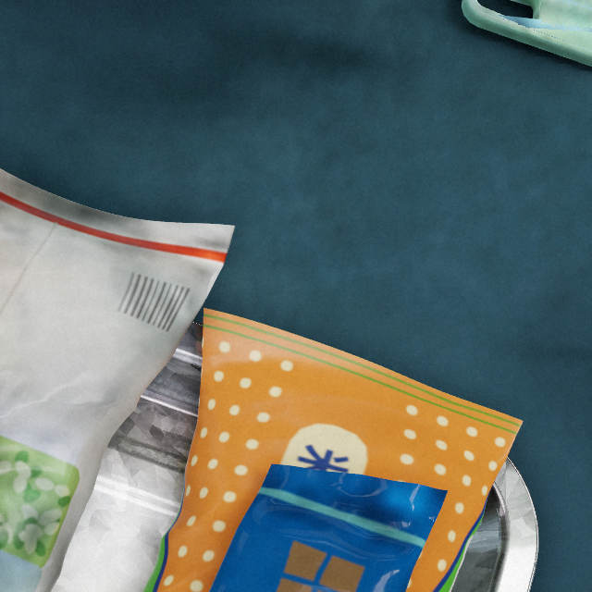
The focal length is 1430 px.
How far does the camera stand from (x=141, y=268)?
1.388 ft

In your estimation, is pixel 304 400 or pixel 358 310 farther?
pixel 358 310

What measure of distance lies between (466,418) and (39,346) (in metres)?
0.13

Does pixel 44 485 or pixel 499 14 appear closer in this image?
pixel 44 485

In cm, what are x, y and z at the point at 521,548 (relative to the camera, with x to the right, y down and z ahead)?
(6.9, 7.7, 43.7)

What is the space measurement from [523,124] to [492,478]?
0.447ft

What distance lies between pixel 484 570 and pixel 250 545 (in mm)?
88

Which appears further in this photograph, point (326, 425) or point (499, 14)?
point (499, 14)

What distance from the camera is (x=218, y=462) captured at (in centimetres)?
41.5

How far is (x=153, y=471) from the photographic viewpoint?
0.44 m

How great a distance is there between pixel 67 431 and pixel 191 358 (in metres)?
0.05

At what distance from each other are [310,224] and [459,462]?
9.9cm

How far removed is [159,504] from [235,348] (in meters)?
0.05

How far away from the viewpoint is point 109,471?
436 millimetres

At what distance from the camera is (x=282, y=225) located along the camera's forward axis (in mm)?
471

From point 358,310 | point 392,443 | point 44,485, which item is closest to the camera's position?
point 44,485

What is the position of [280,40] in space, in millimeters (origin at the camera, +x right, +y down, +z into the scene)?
(-5, -88, 490)

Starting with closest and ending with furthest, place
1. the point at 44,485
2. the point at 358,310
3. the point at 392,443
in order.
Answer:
the point at 44,485 < the point at 392,443 < the point at 358,310

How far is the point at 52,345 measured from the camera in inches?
15.68

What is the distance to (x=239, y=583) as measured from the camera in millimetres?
383

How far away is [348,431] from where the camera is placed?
420 millimetres

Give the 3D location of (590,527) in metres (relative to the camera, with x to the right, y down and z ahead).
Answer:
(0.095, 0.075, 0.462)

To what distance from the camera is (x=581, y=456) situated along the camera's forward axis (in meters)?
0.47
